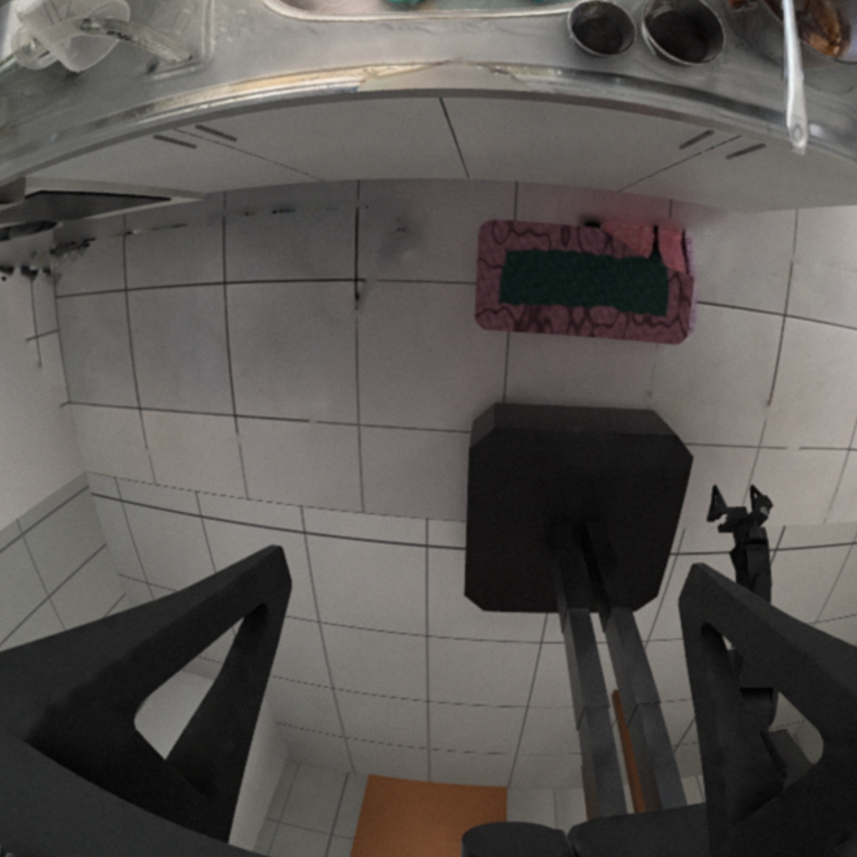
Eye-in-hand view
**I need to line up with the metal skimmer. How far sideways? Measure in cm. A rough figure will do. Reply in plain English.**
Measured sideways from the fingers, the position of the metal skimmer is 24 cm to the right.

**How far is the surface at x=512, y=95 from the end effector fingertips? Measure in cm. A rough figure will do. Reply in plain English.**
Distance from the fingertips to the surface at x=512, y=95: 44 cm.

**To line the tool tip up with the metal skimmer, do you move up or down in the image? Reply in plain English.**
The gripper, to aim squarely at the metal skimmer, must move in the image up.

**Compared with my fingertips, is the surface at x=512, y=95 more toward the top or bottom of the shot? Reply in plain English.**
The surface at x=512, y=95 is nearer the top of the shot than the fingertips.

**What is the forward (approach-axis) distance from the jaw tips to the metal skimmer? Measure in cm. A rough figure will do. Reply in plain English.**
The gripper's remaining advance to be level with the metal skimmer is 26 cm.

